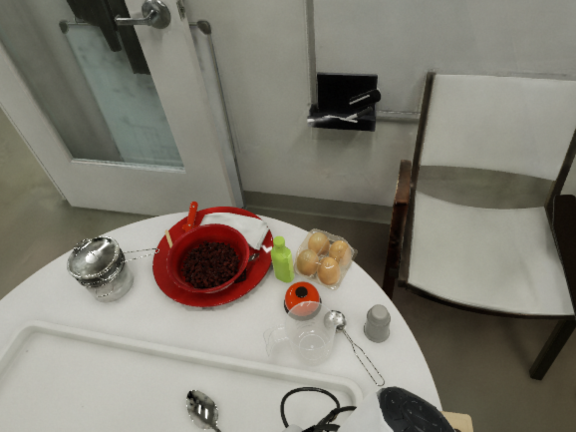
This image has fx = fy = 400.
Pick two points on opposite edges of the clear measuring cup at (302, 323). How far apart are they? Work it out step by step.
Physical size ≈ 9.1 cm
Opposite edges: (296, 357), (307, 301)
Size in pixels = √((307 - 296)² + (357 - 301)²) = 57 px
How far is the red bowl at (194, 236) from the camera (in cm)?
79.5
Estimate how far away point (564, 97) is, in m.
1.148
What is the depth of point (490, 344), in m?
1.397
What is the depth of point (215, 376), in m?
0.684
